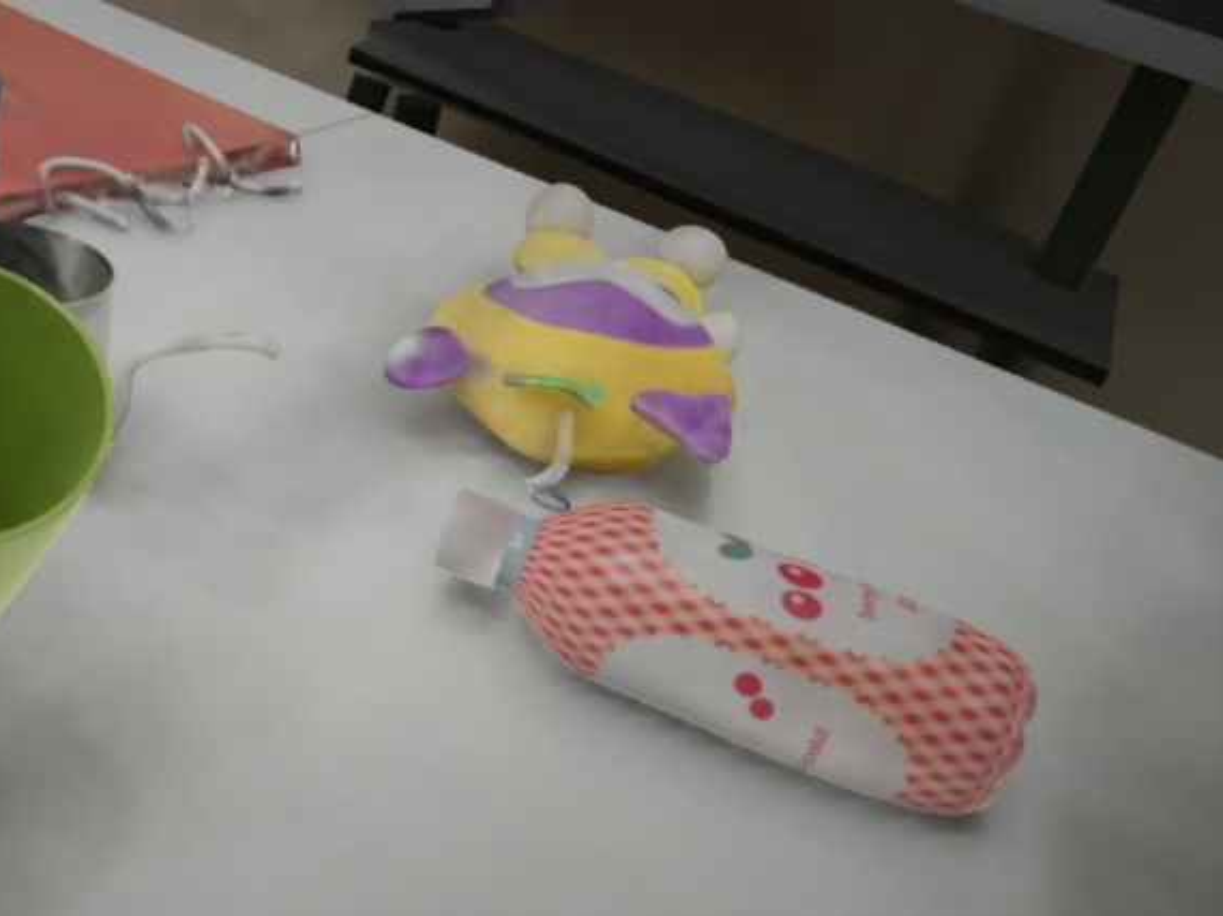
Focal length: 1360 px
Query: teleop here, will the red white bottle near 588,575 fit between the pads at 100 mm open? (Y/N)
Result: Y
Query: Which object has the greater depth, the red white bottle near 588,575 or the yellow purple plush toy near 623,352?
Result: yellow purple plush toy
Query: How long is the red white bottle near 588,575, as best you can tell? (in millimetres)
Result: 179
